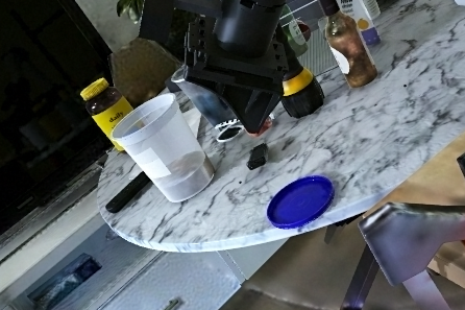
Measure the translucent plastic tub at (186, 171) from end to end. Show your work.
Actual size ≈ 17.0 cm
Edges: (137, 107), (191, 197)
Apparent size = √((191 − 137)² + (197 − 107)²) = 105 px
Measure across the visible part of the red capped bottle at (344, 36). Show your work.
Actual size ≈ 4.8 cm
Edges: (328, 43), (359, 30)
Apparent size = √((359 − 328)² + (43 − 30)²) = 34 px
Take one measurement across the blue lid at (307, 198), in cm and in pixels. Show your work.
Actual size ≈ 8.8 cm
Edges: (268, 218), (332, 186)
Apparent size = √((332 − 268)² + (218 − 186)²) = 72 px
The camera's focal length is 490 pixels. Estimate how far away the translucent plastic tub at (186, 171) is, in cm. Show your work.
Distance from the camera = focal length × actual size ÷ apparent size = 490 × 17.0 ÷ 105 = 79.3 cm
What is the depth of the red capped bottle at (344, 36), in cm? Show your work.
Distance from the camera = focal length × actual size ÷ apparent size = 490 × 4.8 ÷ 34 = 69.2 cm
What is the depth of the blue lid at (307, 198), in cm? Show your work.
Distance from the camera = focal length × actual size ÷ apparent size = 490 × 8.8 ÷ 72 = 59.9 cm
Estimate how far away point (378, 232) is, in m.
0.319
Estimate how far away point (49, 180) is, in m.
1.484
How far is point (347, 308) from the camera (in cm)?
117.0
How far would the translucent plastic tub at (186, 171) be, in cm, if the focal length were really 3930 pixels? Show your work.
Distance from the camera = focal length × actual size ÷ apparent size = 3930 × 17.0 ÷ 105 = 636.3 cm
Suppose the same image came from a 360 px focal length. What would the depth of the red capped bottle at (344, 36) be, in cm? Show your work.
Distance from the camera = focal length × actual size ÷ apparent size = 360 × 4.8 ÷ 34 = 50.8 cm
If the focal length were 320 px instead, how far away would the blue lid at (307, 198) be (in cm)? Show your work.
Distance from the camera = focal length × actual size ÷ apparent size = 320 × 8.8 ÷ 72 = 39.1 cm
